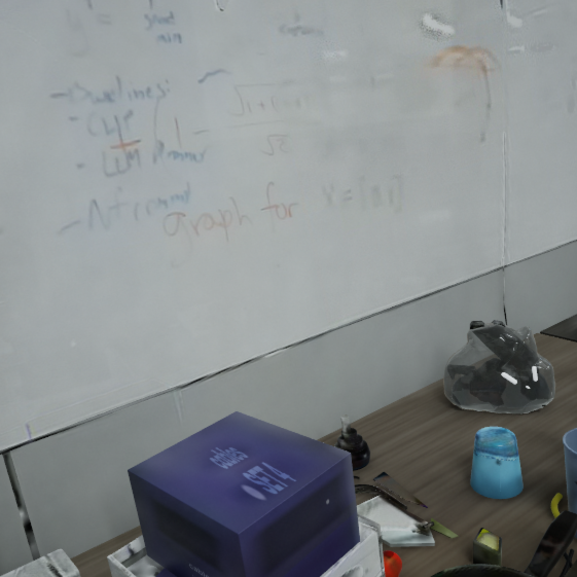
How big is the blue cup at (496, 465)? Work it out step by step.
True size ~ 10.6 cm
Endpoints: (496, 427), (496, 498)
Size in pixels = 498 - 427 = 71 px
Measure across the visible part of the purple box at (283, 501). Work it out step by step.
True size ~ 22.2 cm
Endpoints: (163, 566), (351, 465)
Size in pixels = sqrt((351 - 163)**2 + (566 - 465)**2) = 213 px
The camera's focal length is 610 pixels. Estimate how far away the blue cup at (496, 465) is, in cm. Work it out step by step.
Distance = focal length * true size / size in pixels = 610 * 10.6 / 71 = 91.1 cm
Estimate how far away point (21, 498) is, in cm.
84.2
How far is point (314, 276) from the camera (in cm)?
106.6
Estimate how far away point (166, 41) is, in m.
0.835
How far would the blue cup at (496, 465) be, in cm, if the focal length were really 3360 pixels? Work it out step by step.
Distance = focal length * true size / size in pixels = 3360 * 10.6 / 71 = 501.6 cm
